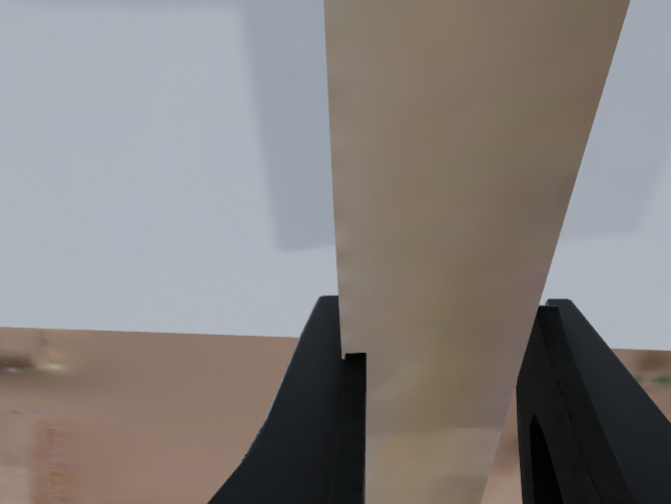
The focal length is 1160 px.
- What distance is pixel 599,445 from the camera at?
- Looks like 9.9cm.
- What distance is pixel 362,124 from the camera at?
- Looks like 7.9cm.
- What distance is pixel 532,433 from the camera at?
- Looks like 12.5cm.
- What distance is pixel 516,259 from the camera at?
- Looks like 9.6cm.
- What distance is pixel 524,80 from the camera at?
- Looks like 7.4cm.
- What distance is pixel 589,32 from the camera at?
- Looks like 7.0cm.
